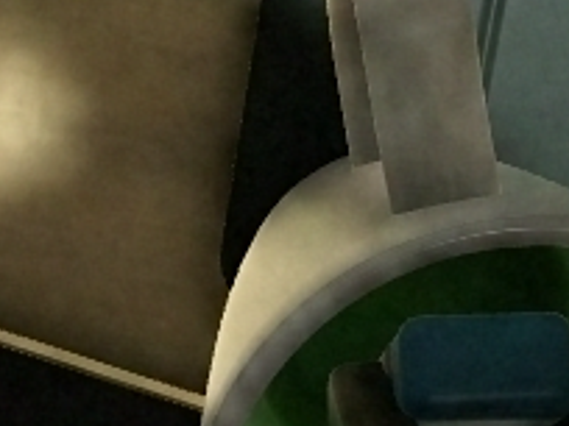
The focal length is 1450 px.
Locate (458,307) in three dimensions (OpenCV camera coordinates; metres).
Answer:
(0.038, 0.021, 0.321)

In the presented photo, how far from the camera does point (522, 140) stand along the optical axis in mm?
323

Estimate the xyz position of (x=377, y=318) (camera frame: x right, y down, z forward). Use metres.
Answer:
(0.020, 0.023, 0.321)

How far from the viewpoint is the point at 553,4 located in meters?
0.319

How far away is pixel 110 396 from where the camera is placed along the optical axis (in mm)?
326

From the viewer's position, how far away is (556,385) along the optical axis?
0.151 metres

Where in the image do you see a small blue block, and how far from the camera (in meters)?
(439, 363), 0.151 meters

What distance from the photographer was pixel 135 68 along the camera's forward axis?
0.331 metres

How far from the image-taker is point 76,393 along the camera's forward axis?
32.5 centimetres

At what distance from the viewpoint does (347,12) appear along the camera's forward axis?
24.5cm

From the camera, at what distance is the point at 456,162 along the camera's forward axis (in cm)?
19.2
